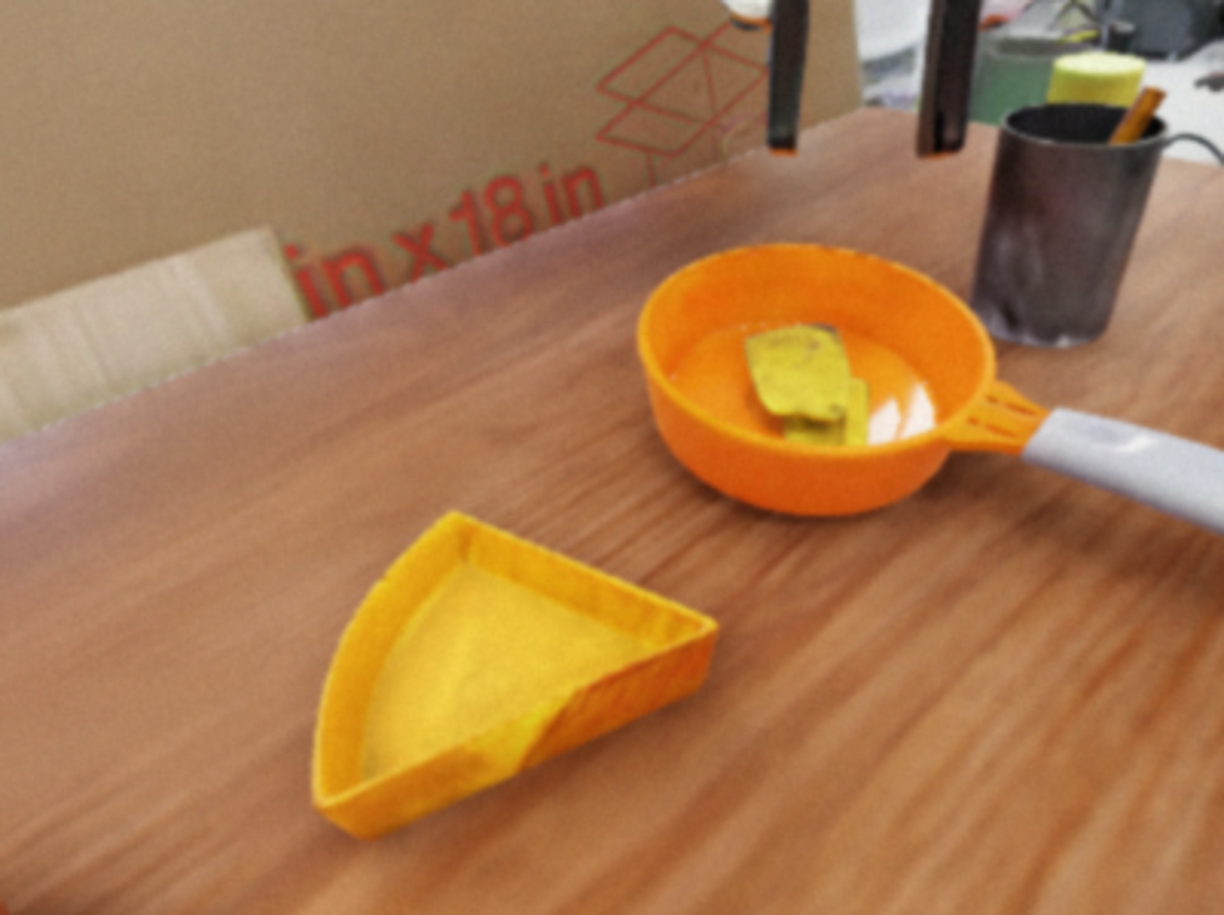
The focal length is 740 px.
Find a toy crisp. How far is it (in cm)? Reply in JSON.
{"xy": [822, 382], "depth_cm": 18.9}
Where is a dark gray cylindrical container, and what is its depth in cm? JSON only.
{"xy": [1079, 230], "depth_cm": 20.4}
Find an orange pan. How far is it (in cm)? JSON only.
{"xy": [712, 321], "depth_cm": 22.5}
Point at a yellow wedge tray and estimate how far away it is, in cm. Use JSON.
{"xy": [486, 605], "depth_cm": 15.9}
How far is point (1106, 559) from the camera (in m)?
0.162
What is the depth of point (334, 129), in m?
0.300
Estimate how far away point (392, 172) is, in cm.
31.9
